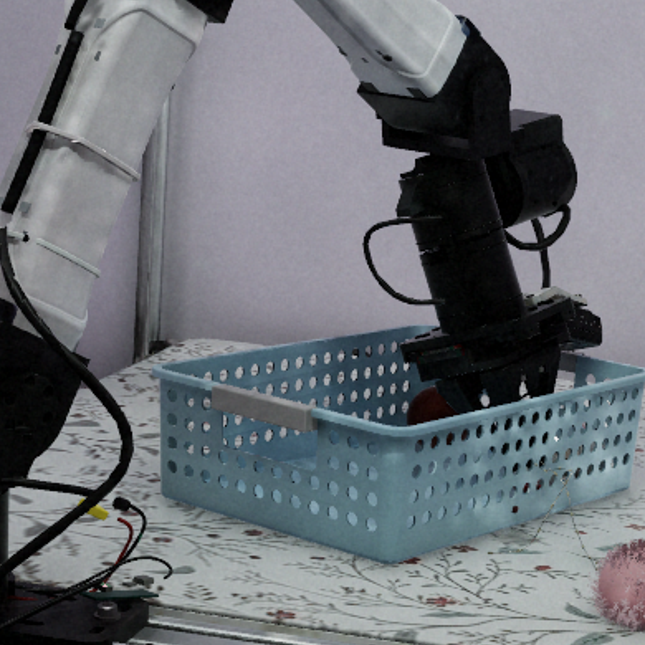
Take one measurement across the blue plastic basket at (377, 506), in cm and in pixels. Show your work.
Real size ≈ 32.6 cm
Edge pixels: (160, 481), (641, 407)
Size in pixels = sqrt((641 - 160)^2 + (481 - 407)^2) = 487 px
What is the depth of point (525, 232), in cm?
171.5
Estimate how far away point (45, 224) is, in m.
0.982
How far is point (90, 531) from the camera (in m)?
1.159
